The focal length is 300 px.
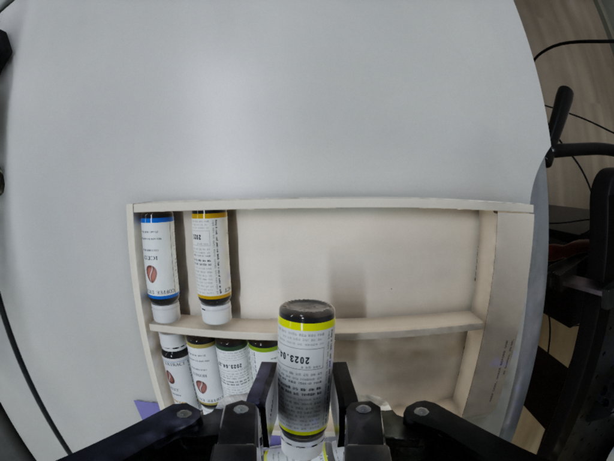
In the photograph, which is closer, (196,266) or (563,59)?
(196,266)

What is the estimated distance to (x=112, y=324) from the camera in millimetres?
216

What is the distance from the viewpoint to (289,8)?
0.182 metres

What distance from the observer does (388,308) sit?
0.207 meters

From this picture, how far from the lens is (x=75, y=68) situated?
187 millimetres

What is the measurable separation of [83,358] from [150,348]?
122mm

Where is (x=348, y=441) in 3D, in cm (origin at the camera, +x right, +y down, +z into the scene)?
(1.2, 5.9, 6.9)

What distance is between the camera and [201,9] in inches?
7.16

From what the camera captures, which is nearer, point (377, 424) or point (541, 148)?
point (377, 424)

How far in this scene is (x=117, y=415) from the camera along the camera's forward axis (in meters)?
0.232

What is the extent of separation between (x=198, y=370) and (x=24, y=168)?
0.259 meters

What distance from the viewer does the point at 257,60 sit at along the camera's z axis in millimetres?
188

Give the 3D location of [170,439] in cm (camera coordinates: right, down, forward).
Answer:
(-4.0, 6.2, 6.7)

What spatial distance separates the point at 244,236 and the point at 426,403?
0.505 ft

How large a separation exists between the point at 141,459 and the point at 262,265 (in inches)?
6.02

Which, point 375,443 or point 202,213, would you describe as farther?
point 202,213

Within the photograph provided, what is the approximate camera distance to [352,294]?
206 millimetres
